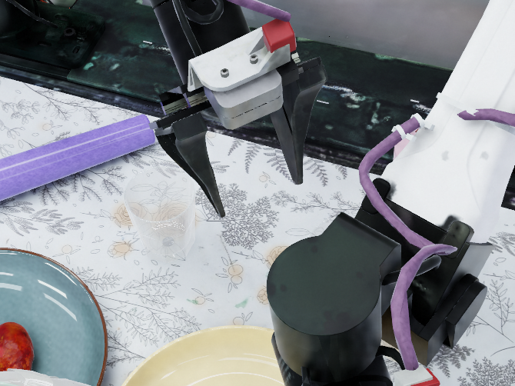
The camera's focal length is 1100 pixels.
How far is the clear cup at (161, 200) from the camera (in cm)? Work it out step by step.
Real size ≈ 8.4 cm
Endpoints: (148, 167), (184, 256)
Size in the image = √((184 - 148)² + (256 - 167)²) = 96 px
Distance = focal length × real size / size in the image = 1100 × 8.4 / 96 = 96.2 cm
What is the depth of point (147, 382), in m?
0.873
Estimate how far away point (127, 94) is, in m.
1.089
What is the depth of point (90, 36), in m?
1.121
